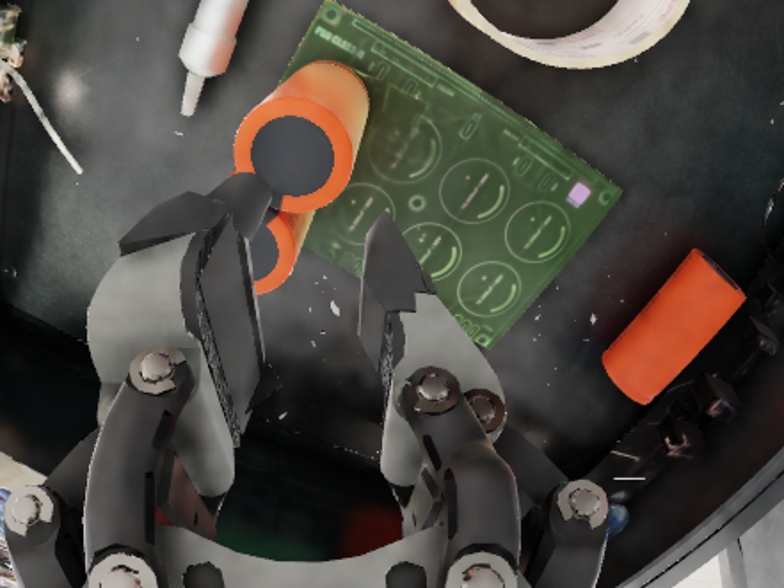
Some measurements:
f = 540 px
Ignoring sideways offset, the spot at (320, 478) is ahead of the fingertips along the gripper's pointing direction by 3 cm.
In the gripper's forward direction, the gap from the tips to the spot at (477, 38) measures 10 cm.
The gripper's remaining advance to be level with the spot at (502, 132) is 9 cm.
The left-right offset of the spot at (477, 38) with respect to the end effector is 6 cm to the right.
For alignment with the spot at (502, 132), the direction of travel is right.
